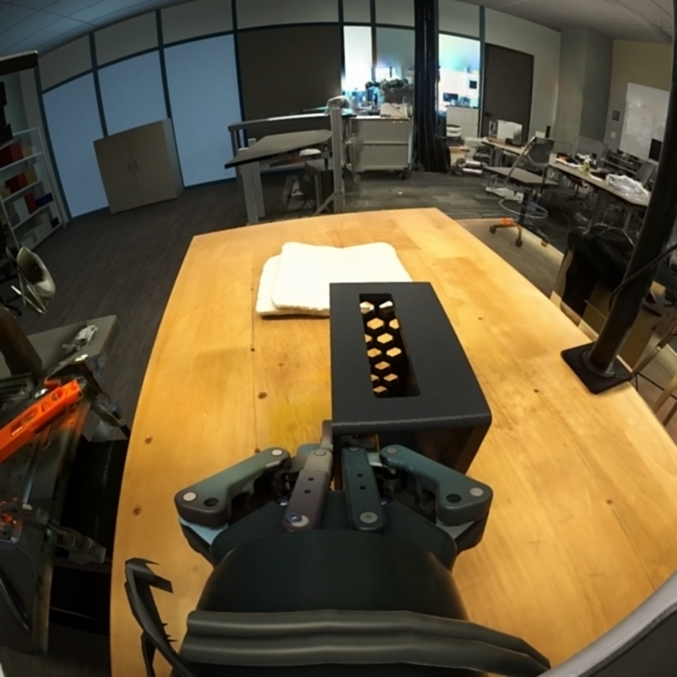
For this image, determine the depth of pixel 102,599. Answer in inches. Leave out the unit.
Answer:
26.0
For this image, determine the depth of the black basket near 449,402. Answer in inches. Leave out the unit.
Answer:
6.3
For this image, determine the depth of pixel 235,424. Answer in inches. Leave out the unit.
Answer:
12.9
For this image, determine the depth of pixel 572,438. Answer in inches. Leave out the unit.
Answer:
11.4
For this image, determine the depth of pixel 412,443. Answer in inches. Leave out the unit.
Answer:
11.2
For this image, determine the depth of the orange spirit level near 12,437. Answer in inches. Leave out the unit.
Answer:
12.0
